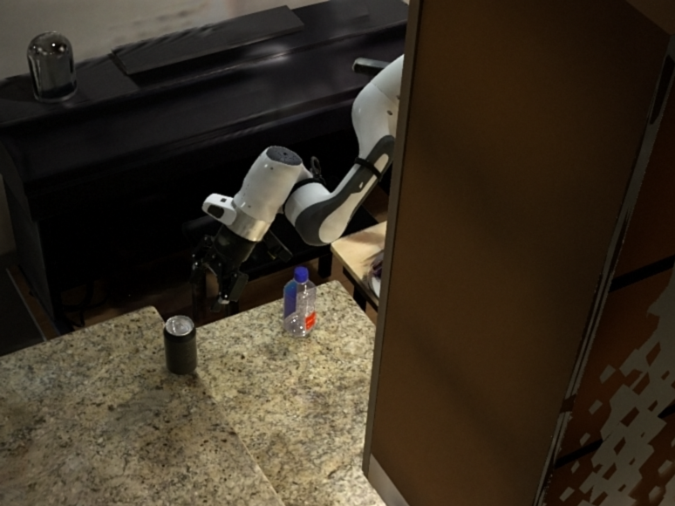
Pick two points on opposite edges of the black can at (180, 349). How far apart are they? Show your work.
Actual size ≈ 12.6 cm
Edge pixels: (179, 315), (181, 375)
Size in pixels = sqrt((181 - 179)^2 + (375 - 315)^2) = 60 px
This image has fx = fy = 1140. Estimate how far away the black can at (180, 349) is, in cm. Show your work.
Distance from the camera = focal length * actual size / size in pixels = 1140 * 12.6 / 60 = 239.4 cm
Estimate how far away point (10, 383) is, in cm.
228.9
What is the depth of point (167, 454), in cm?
221.4
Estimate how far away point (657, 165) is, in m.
0.964
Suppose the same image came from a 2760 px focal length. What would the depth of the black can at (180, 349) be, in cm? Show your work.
Distance from the camera = focal length * actual size / size in pixels = 2760 * 12.6 / 60 = 579.6 cm
